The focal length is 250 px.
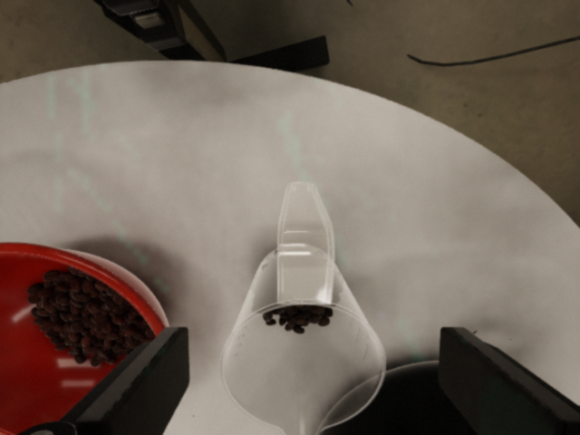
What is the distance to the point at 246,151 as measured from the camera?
0.585 feet

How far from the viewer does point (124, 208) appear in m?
0.190

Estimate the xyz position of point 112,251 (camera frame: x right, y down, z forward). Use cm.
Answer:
(-13.9, 2.7, 20.0)

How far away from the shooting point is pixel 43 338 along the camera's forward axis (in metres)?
0.208

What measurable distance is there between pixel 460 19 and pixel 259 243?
97.6cm

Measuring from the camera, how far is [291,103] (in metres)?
0.169

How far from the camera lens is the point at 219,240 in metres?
0.198

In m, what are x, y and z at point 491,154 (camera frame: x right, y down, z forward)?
(0.142, -0.044, 0.180)

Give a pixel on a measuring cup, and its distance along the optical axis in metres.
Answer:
[277,379], 0.158 metres

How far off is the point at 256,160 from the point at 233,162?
0.055ft

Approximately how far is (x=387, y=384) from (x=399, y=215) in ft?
0.449

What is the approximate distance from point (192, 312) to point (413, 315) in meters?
0.190

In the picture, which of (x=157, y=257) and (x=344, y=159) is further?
(x=157, y=257)

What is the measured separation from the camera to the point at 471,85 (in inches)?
31.68

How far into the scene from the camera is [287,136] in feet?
0.576

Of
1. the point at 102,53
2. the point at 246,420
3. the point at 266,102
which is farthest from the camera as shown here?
the point at 102,53

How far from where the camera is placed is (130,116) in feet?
0.562

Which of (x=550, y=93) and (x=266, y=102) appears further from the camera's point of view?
(x=550, y=93)
